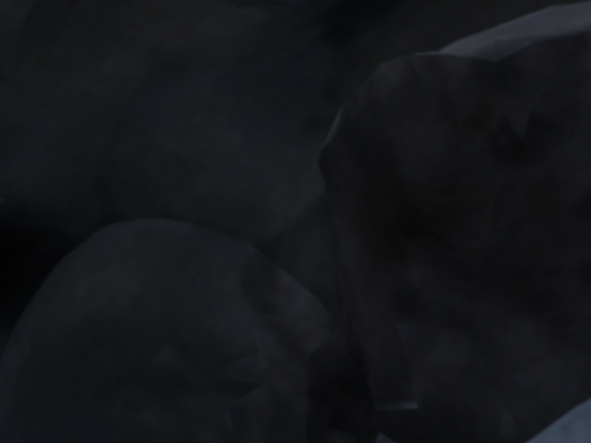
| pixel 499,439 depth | 0.249 m. |
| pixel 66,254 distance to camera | 0.295 m. |
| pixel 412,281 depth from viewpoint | 0.245 m. |
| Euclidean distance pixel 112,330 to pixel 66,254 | 0.017 m. |
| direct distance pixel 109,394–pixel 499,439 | 0.058 m. |
